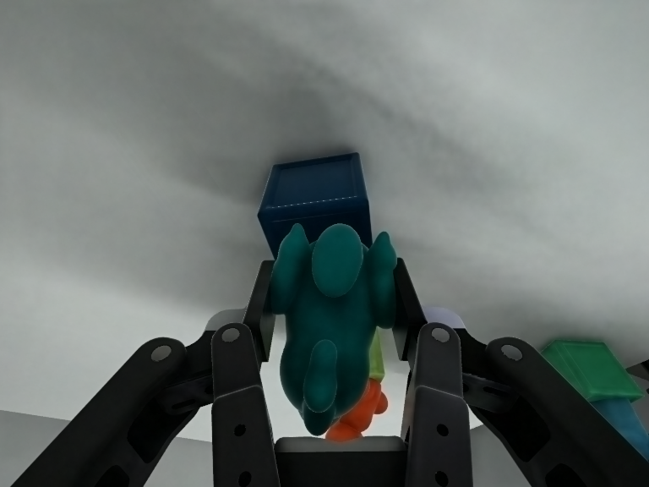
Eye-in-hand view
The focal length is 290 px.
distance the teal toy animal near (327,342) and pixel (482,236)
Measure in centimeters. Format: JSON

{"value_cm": 17.3}

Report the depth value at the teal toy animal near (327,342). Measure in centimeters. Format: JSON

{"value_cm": 9.4}

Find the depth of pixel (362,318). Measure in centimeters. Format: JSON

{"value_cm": 10.9}

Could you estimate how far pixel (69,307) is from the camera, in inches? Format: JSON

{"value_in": 11.1}

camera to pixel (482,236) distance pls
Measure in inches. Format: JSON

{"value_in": 8.6}

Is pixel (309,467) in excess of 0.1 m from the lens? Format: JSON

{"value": false}

